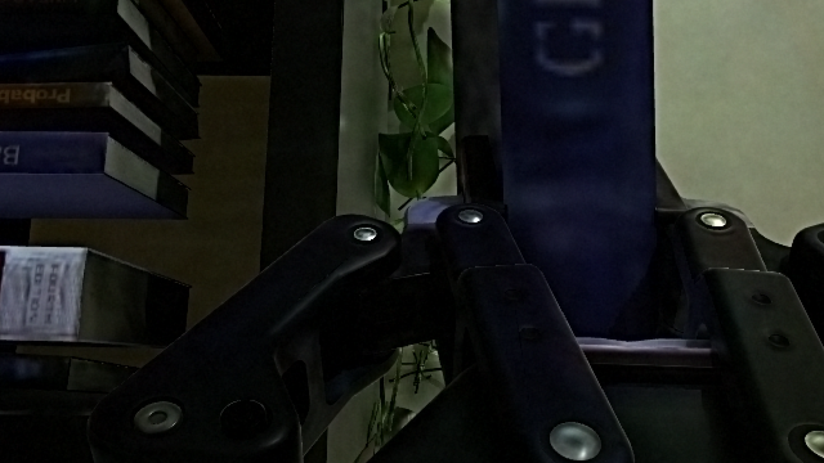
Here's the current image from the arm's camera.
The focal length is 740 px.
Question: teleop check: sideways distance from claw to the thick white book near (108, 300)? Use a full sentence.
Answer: The left/right displacement of the thick white book near (108, 300) relative to the tool tip is 0.216 m to the left.

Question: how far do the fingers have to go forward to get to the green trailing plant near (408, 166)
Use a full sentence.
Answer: Measured along the approach axis, the fingertips are short of the green trailing plant near (408, 166) by 0.382 m.

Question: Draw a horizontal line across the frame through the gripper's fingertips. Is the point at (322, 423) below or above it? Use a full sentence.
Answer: In the frame, the point at (322, 423) is below the gripper's fingertips.

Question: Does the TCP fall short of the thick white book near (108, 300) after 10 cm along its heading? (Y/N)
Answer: Y

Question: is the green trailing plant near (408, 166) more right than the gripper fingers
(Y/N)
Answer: N

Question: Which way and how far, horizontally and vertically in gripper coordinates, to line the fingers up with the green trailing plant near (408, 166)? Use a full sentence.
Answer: The alignment correction needed for the green trailing plant near (408, 166) in the gripper frame is 0.044 m to the left and 0.178 m down.

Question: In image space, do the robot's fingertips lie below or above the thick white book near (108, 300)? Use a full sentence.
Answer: The robot's fingertips appear above the thick white book near (108, 300) in the image.

